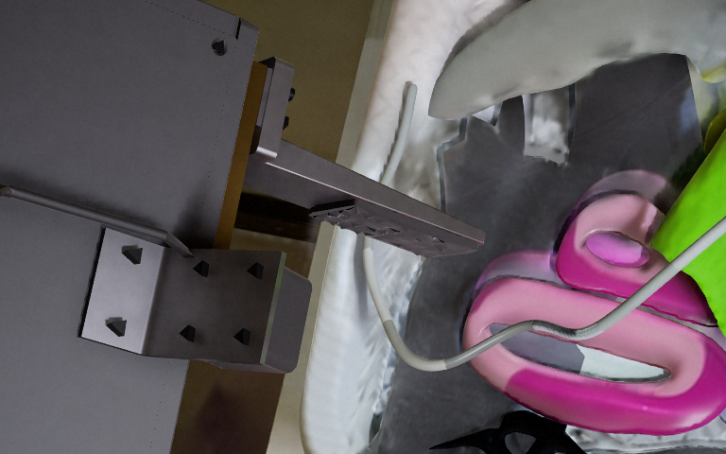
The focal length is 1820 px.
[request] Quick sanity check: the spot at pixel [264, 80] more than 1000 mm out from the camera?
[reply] Nope
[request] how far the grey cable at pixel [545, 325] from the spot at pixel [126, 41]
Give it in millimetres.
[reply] 242
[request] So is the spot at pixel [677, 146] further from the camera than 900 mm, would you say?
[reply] Nope
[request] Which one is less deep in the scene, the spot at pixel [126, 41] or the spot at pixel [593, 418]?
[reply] spot at pixel [126, 41]
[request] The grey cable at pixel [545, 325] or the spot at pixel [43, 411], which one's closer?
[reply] spot at pixel [43, 411]
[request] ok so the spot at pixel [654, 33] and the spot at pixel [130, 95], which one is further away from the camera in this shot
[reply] spot at pixel [654, 33]
